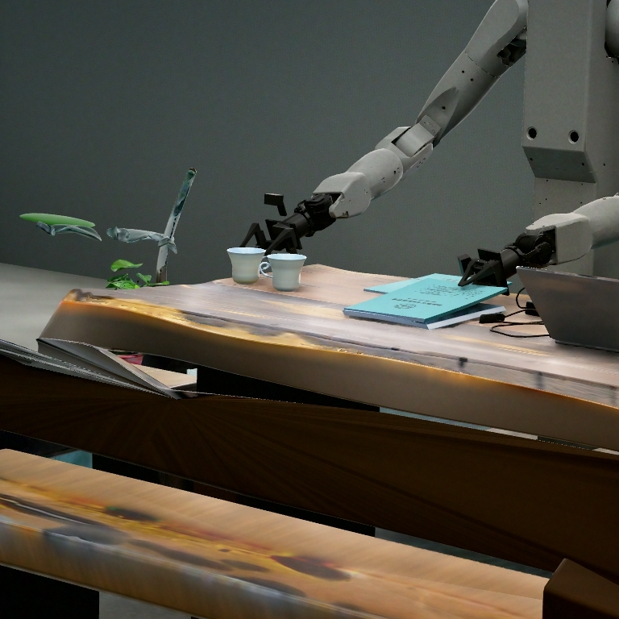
Q: How far from the camera would you say the white cup seen at x=285, y=272 is in centimeters? Just the number.
A: 468
Q: How much is the distance from the charger cord seen at x=490, y=317 to point x=550, y=251 in centimeters? Just the number.
A: 32
Q: Tell me the distance from the viewpoint to the teal booklet seen at x=425, y=299. Give it in centimeters. Just the number.
A: 442
